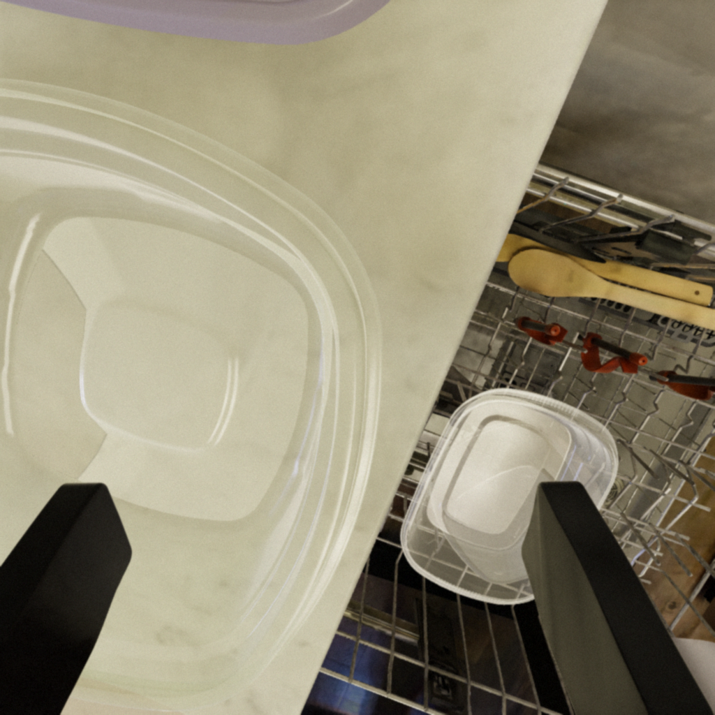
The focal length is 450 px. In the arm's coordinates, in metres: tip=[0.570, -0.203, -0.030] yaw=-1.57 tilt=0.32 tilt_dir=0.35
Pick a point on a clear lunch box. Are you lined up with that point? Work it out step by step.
Clear lunch box: at (509, 450)
Spot straight below the gripper: (341, 446)
Offset right in the image ≈ 0.120 m
Offset up in the image ≈ -0.150 m
Image right, in the arm's axes = (cos(yaw), sin(yaw)) = (cos(-1.57), sin(-1.57)) = (0.001, -1.000)
Image up, in the arm's axes = (-sin(yaw), cos(yaw)) = (1.000, 0.001)
Move = offset right × image right + offset up × image up = 0.120 × (0.001, -1.000) + (-0.150) × (1.000, 0.001) = (-0.150, -0.120) m
Goal = tip + move = (0.570, -0.203) + (-0.150, -0.120) = (0.420, -0.323) m
Distance to move = √((-0.150)² + (-0.120)²) = 0.192 m
Lined up (within 0.02 m)? 0.192 ≥ 0.02, so no
